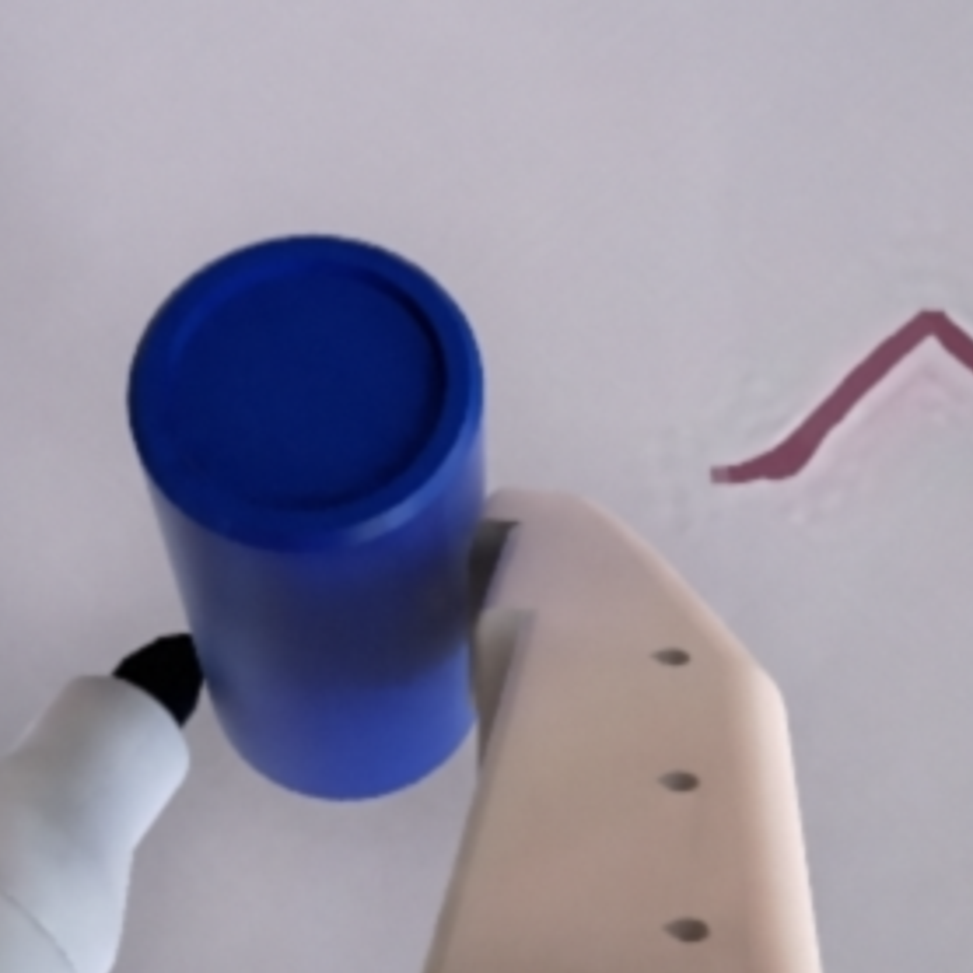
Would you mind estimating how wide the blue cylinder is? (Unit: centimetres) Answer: 1.6 centimetres
